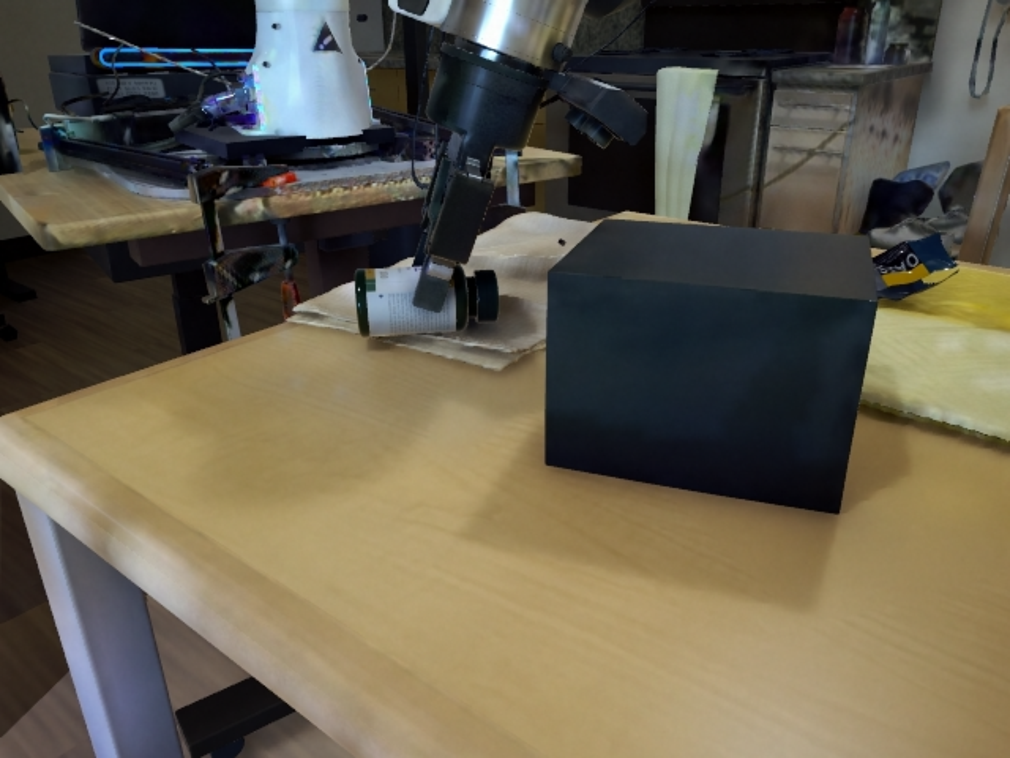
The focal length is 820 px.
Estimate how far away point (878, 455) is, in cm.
45.1
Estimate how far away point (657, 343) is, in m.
0.396
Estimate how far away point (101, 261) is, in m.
1.325
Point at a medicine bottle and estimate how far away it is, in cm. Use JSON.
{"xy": [390, 316], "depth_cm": 58.4}
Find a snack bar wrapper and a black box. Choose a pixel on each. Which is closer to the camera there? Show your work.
Snack bar wrapper: pixel (928, 251), depth ≈ 64.4 cm
Black box: pixel (777, 357), depth ≈ 37.8 cm
Comparison: 37.8 < 64.4
Answer: black box
